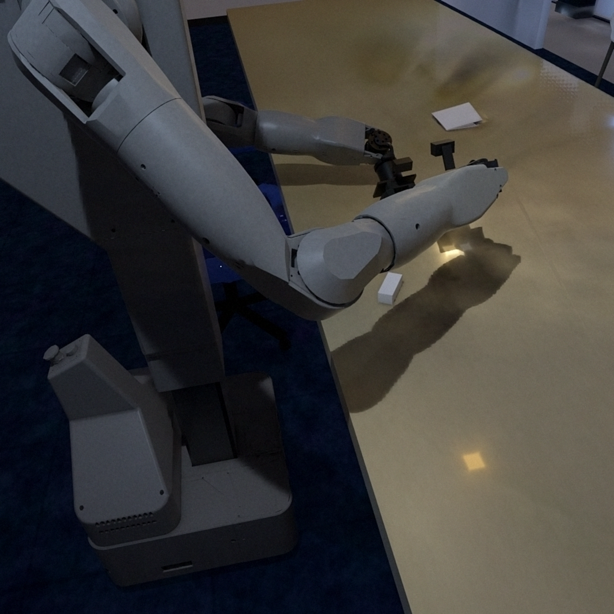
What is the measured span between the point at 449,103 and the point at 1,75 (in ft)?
5.10

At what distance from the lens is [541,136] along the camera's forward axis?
172.3 centimetres

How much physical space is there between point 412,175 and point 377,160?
10.2 cm

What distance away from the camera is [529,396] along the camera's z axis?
0.93 m

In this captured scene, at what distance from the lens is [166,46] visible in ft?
2.74

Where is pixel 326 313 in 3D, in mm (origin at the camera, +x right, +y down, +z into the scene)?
(27, 9, 757)

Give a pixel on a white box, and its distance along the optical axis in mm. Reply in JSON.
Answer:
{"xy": [387, 291], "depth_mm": 1139}

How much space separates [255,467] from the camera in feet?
4.82

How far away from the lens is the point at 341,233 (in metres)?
0.76

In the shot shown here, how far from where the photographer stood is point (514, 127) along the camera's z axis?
5.885 ft

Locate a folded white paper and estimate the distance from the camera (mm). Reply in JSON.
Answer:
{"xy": [450, 114], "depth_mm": 1881}

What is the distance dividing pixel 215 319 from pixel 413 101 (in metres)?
1.22

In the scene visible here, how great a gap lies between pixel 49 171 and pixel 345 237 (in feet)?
1.70

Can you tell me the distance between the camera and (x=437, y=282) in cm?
119.2

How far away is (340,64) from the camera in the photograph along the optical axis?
2.45 metres

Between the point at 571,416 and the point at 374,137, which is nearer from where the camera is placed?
the point at 571,416

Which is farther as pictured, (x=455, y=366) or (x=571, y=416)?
(x=455, y=366)

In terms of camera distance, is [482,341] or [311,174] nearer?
[482,341]

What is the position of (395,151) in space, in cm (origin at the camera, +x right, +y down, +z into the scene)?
(27.1, -47.2, 171.4)
